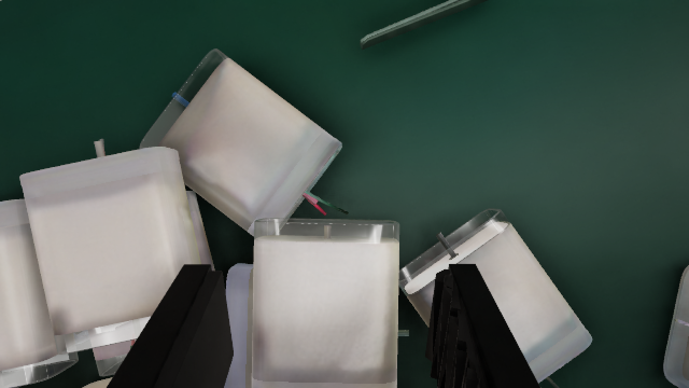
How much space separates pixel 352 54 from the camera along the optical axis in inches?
6.18

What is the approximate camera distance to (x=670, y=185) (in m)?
0.16

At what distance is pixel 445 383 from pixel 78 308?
9.8 cm

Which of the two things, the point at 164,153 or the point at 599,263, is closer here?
the point at 164,153

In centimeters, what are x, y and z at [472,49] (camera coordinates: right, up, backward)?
(4.5, 5.1, -15.7)

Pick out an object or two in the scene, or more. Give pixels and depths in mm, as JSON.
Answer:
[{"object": "white block", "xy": [108, 239], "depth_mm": 121}, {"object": "long thin strip", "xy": [463, 4], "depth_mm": 151}]

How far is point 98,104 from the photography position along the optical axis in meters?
0.16

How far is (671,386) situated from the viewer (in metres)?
0.16

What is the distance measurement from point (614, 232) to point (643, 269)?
0.02 metres

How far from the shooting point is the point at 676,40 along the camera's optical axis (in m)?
0.16

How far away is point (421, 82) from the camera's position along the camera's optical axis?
0.514 feet

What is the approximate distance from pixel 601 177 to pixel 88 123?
0.18m

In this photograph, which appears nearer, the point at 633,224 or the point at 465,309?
the point at 465,309

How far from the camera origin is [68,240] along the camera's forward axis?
121 millimetres

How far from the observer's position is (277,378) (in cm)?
12.1

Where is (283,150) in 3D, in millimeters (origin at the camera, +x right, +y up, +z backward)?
(-19, 14, -139)

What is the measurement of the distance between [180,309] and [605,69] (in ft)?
0.52

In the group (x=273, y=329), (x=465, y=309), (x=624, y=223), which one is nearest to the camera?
(x=465, y=309)
